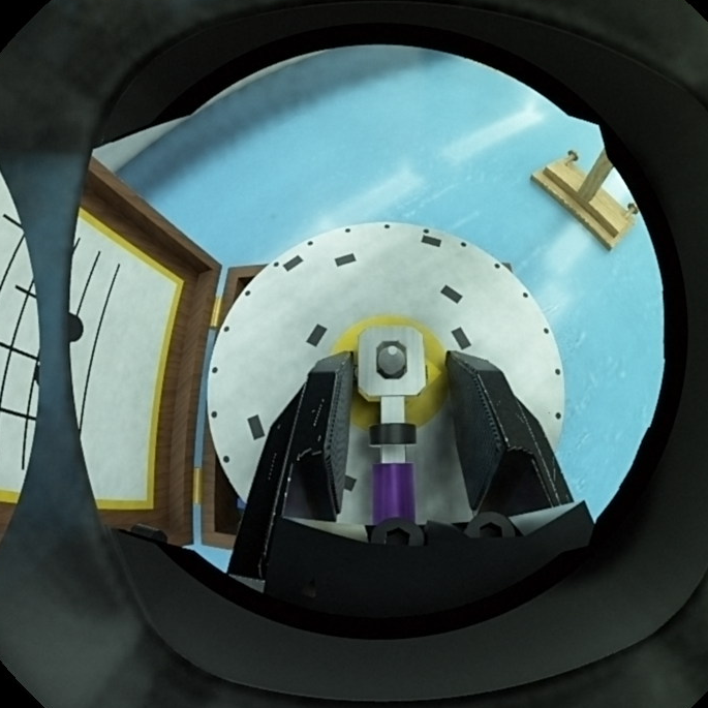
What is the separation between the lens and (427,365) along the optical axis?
109 mm

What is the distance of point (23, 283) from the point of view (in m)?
0.074

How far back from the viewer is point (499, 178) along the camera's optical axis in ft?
0.816

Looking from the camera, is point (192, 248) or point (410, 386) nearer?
point (410, 386)

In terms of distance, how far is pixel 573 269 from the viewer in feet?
0.702

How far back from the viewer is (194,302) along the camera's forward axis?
164mm

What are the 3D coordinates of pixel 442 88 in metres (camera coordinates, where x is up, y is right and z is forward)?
(0.339, 0.109, 0.312)

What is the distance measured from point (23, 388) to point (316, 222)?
21.8cm

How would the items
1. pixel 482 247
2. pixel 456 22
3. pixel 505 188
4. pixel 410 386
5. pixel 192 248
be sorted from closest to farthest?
pixel 456 22, pixel 410 386, pixel 192 248, pixel 482 247, pixel 505 188

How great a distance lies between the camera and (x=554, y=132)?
0.913 feet

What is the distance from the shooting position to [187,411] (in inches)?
5.57

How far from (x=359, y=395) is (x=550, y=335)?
76mm

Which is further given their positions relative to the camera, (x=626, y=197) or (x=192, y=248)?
(x=626, y=197)

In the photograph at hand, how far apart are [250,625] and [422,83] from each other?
0.484 metres

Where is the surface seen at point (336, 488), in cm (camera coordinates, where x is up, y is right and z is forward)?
(-3.0, -0.4, 6.8)

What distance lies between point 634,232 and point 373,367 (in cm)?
32.6

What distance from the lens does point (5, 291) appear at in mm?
67
